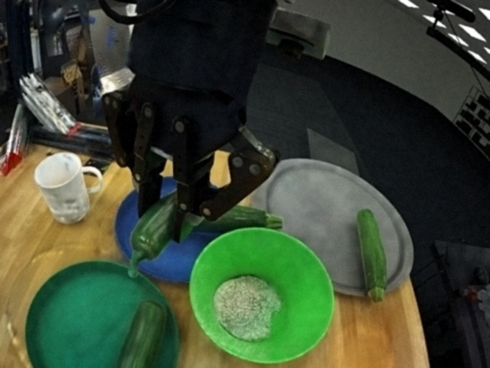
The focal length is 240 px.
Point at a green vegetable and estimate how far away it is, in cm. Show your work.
Location: (157, 225)
Edge pixels: (138, 220), (168, 244)
Span in the image = sqrt((168 - 138)^2 + (244 - 220)^2) = 38 px
Physical span ≈ 3.0 cm
Depth = focal length * physical span / span in the image = 240 * 3.0 / 38 = 18.9 cm
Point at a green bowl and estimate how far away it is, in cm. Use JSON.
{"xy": [290, 342], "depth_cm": 22.3}
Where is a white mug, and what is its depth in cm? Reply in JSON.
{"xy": [72, 203], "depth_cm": 27.3}
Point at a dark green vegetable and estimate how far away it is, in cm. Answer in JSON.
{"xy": [149, 336], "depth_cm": 19.6}
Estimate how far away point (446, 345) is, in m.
0.798
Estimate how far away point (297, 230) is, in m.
0.389
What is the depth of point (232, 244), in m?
0.285
